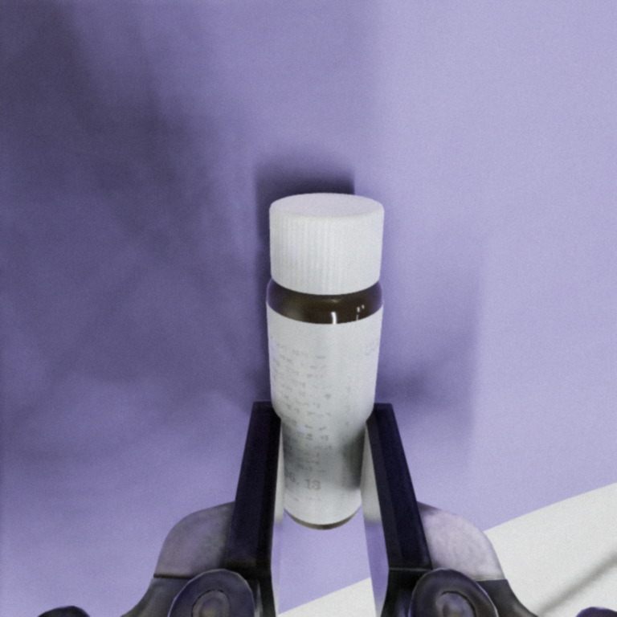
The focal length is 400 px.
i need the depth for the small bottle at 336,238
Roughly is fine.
~0.07 meters

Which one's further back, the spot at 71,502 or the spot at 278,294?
the spot at 71,502

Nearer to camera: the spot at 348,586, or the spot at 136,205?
the spot at 136,205

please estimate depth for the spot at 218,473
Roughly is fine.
~0.12 meters

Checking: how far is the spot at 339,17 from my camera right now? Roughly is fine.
~0.08 meters

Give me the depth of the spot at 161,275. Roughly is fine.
~0.10 meters

